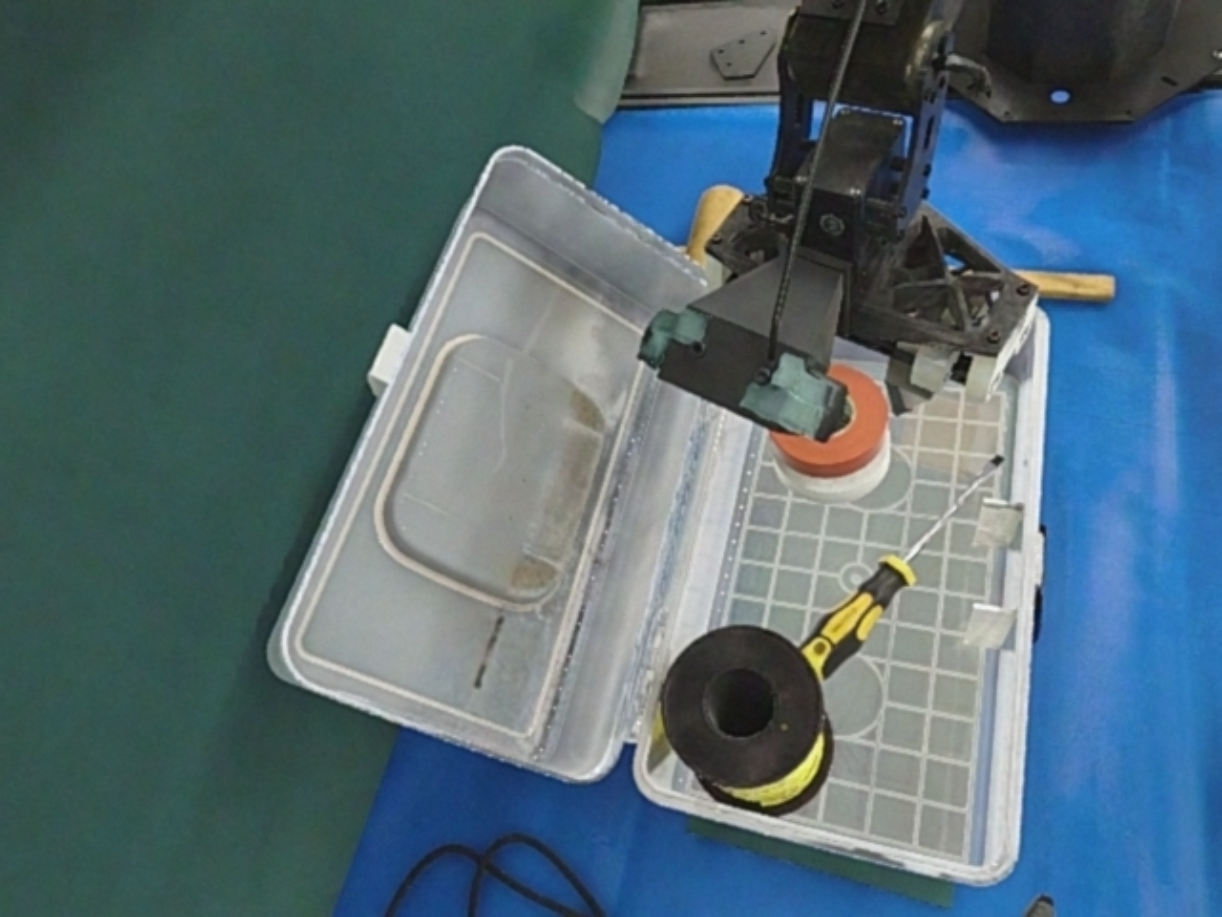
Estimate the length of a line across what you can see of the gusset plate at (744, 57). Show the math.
Physical size ≈ 5.8 cm
Edge pixels: (718, 69), (776, 44)
Size in the image = √((776 - 718)² + (69 - 44)²) = 63 px
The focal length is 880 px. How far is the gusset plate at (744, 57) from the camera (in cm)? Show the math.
Depth = focal length · physical size / size in the image = 880 · 5.8 / 63 = 81.0 cm
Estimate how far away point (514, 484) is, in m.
0.516
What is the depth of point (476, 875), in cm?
49.8
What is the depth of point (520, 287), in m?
0.571
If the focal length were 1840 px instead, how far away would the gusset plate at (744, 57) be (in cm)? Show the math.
Depth = focal length · physical size / size in the image = 1840 · 5.8 / 63 = 169.4 cm
